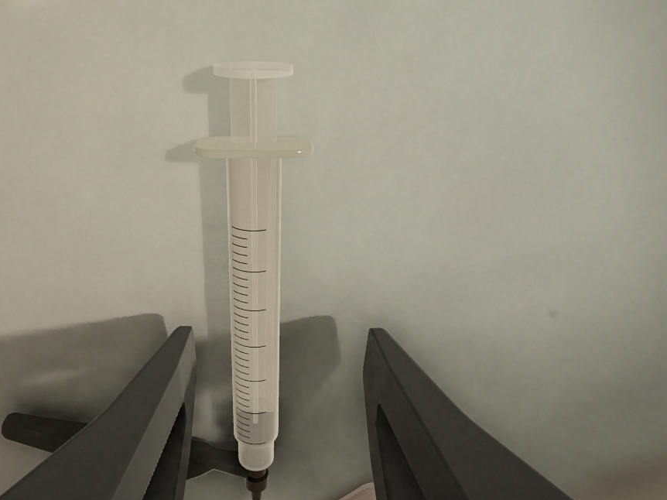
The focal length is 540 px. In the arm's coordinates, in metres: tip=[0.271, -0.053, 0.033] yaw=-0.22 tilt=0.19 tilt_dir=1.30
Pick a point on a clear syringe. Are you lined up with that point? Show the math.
Clear syringe: at (247, 86)
Spot straight below the gripper: (279, 324)
Offset right in the picture ~ -0.006 m
Offset up in the picture ~ 0.053 m
Picture right, in the arm's axes = (cos(yaw), sin(yaw)) = (cos(-0.22), sin(-0.22)) = (0.976, -0.218)
Picture up, in the arm's axes = (-sin(yaw), cos(yaw)) = (0.218, 0.976)
Move = offset right * picture right + offset up * picture up = -0.006 * (0.976, -0.218) + 0.053 * (0.218, 0.976) = (0.006, 0.053) m
Target = tip + move = (0.271, -0.053) + (0.006, 0.053) = (0.277, 0.000) m
Distance to move = sqrt(0.006**2 + 0.053**2) = 0.053 m
Lined up (within 0.02 m)? 0.053 >= 0.02, so no
